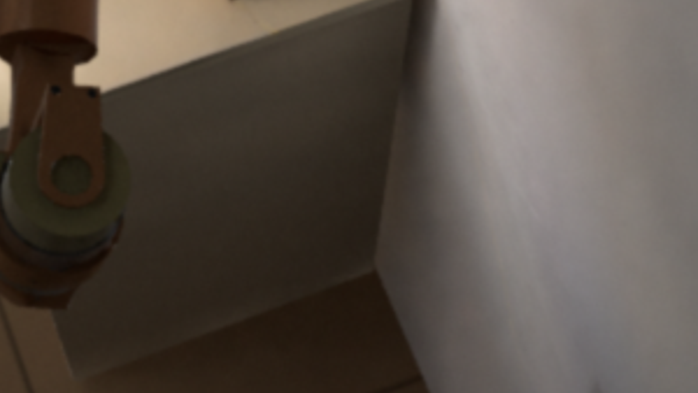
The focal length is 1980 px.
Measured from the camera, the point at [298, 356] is 217 cm away.
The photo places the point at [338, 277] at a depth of 218 cm.
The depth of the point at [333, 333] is 218 cm.
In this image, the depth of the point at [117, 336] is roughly 206 cm.
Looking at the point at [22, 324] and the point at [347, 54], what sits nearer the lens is the point at [347, 54].
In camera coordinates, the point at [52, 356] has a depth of 216 cm.
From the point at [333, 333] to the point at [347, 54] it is 61 cm.
